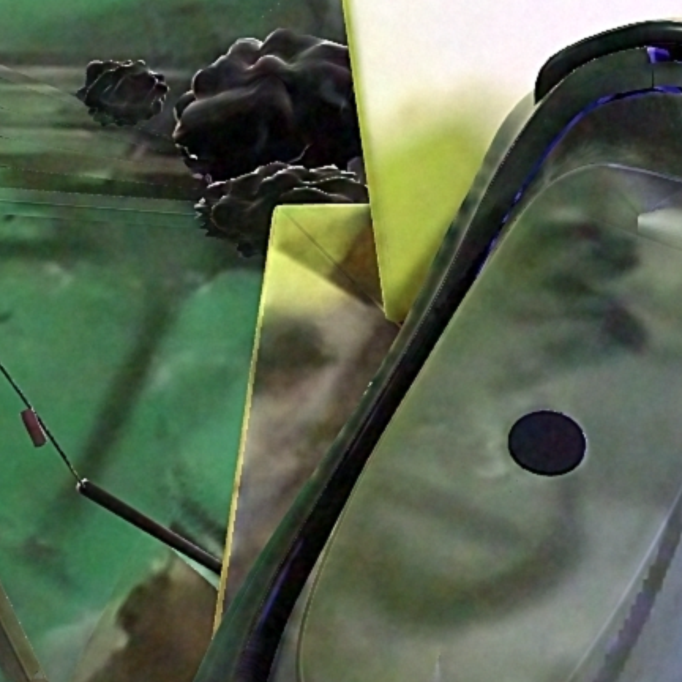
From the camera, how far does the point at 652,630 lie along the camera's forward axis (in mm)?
133

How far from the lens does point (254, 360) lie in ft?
1.867

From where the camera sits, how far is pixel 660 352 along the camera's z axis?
149 mm

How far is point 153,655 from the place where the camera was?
1.059 metres

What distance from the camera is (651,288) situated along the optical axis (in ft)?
0.507

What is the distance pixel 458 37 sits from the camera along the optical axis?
1.535ft

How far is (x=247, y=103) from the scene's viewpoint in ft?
5.162

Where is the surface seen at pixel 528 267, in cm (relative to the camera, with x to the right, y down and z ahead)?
(2.5, -1.0, 15.9)

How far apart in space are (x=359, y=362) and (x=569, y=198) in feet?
1.303

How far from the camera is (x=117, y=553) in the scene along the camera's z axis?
52.89 inches

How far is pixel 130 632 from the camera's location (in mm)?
1080

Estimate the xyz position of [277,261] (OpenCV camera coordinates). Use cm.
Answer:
(-3.2, -4.2, 62.1)

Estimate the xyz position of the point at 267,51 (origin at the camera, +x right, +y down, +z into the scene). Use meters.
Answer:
(-0.105, -0.420, 1.709)
